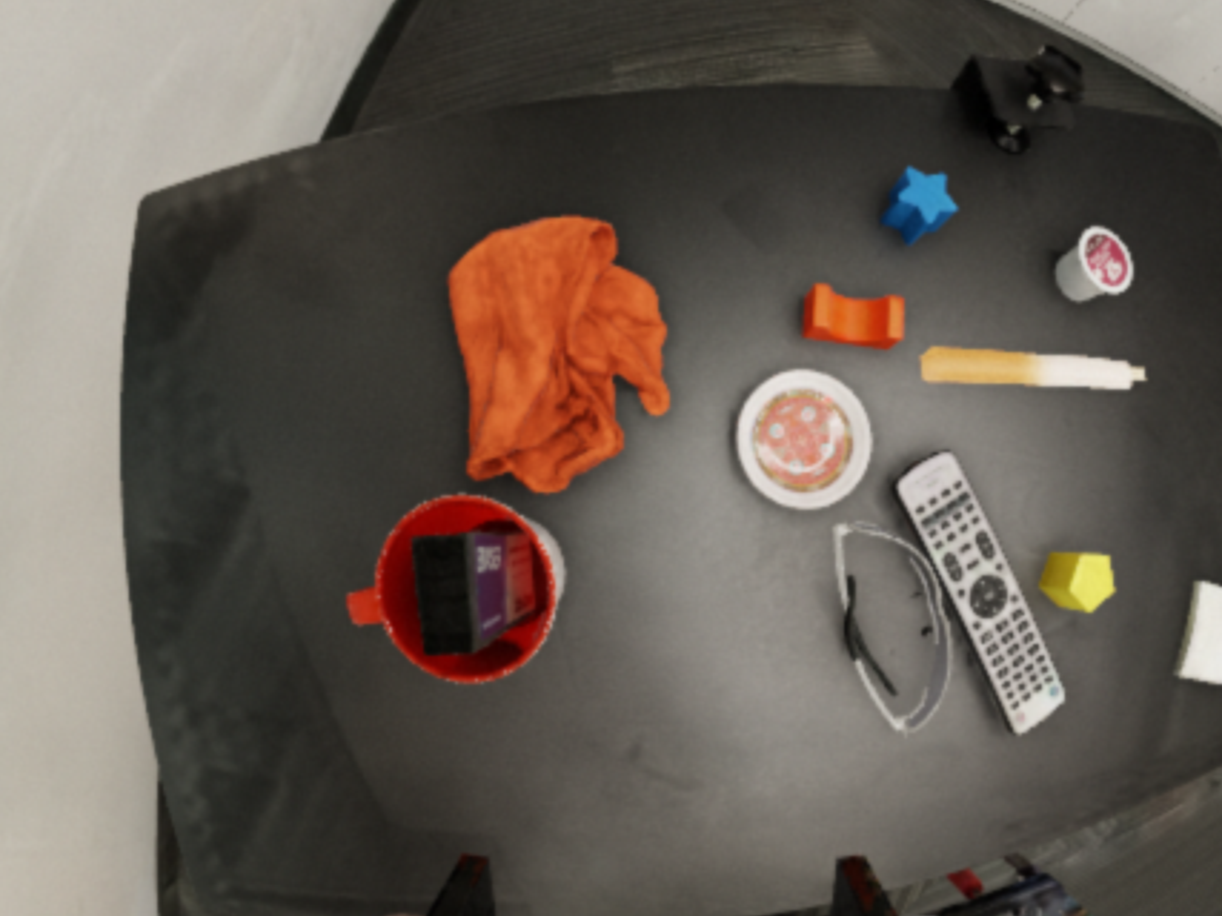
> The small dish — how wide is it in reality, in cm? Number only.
8.6
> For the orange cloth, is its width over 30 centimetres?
No
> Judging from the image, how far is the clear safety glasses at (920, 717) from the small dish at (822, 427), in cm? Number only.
20.2
